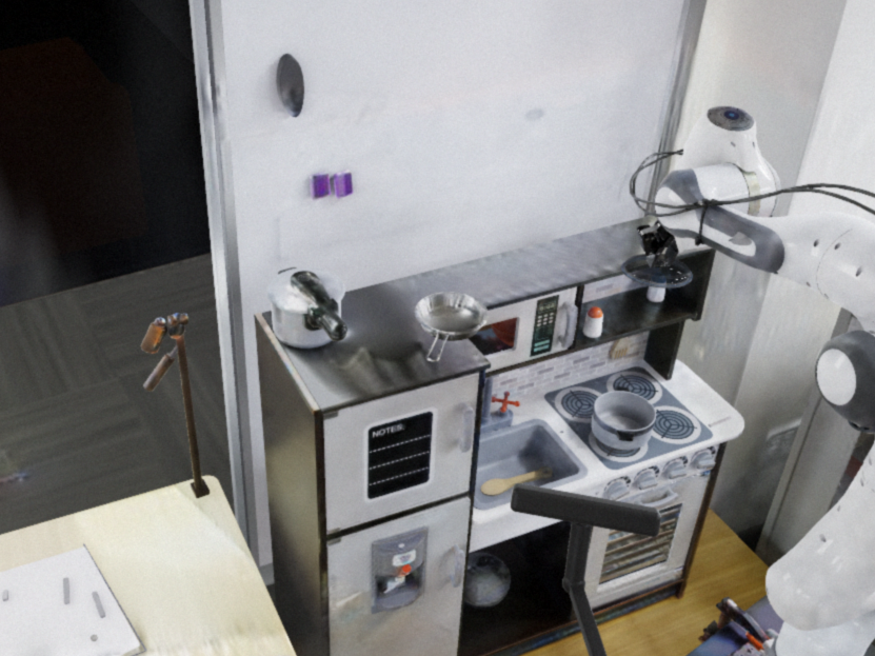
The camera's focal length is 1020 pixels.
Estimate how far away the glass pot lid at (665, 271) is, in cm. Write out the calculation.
Physical size ≈ 11.8 cm
Edges: (622, 271), (690, 271)
Apparent size = 690 - 622 = 68 px
Depth = focal length * physical size / apparent size = 1020 * 11.8 / 68 = 177.0 cm
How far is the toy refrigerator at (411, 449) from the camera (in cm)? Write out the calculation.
Physical size ≈ 26.0 cm
Edges: (325, 474), (473, 432)
Apparent size = sqrt((473 - 325)^2 + (474 - 432)^2) = 154 px
Depth = focal length * physical size / apparent size = 1020 * 26.0 / 154 = 172.2 cm
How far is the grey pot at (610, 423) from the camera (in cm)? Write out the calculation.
Physical size ≈ 12.1 cm
Edges: (592, 410), (653, 426)
Apparent size = sqrt((653 - 592)^2 + (426 - 410)^2) = 63 px
Depth = focal length * physical size / apparent size = 1020 * 12.1 / 63 = 195.9 cm
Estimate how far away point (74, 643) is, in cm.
188.9
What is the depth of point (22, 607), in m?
1.958
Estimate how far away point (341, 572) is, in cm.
185.3
